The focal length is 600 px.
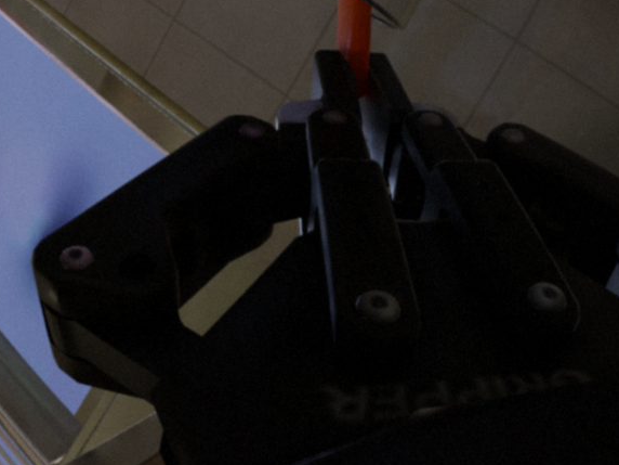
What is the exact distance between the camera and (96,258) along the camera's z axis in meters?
0.086

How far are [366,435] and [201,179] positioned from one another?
0.064 meters

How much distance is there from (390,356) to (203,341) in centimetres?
2.5

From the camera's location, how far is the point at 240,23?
1.312 feet

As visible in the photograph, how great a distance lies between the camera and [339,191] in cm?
9.7

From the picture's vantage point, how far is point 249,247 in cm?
12.8

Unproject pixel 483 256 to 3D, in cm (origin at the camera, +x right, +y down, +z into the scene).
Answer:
(2.7, 0.4, 9.1)

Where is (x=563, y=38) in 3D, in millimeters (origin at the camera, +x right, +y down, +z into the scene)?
(155, -109, 325)

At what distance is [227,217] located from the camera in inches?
5.05

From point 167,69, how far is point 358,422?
0.398 meters

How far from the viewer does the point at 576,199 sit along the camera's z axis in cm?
11.6

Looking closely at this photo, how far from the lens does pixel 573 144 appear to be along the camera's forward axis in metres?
0.332

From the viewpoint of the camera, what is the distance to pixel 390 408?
7.4 centimetres

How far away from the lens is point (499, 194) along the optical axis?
10.1 centimetres

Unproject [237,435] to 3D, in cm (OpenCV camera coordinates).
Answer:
(-0.8, 2.4, 6.9)
